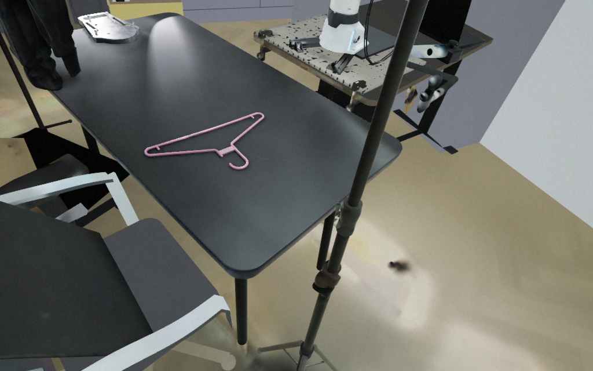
distance from camera to the pink hanger at pixel (226, 151) (inches): 38
farther from camera (the black hanging rod at pixel (376, 131) vs the metal plate at pixel (116, 32)): metal plate
camera range to the black garment at pixel (25, 17) (inches): 40
foreground pick, point (308, 146) vs point (19, 82): point (308, 146)
depth to point (2, 6) (inches): 37
camera-nearest of point (38, 115) and point (147, 162): point (147, 162)
point (286, 225) depth (inches): 32
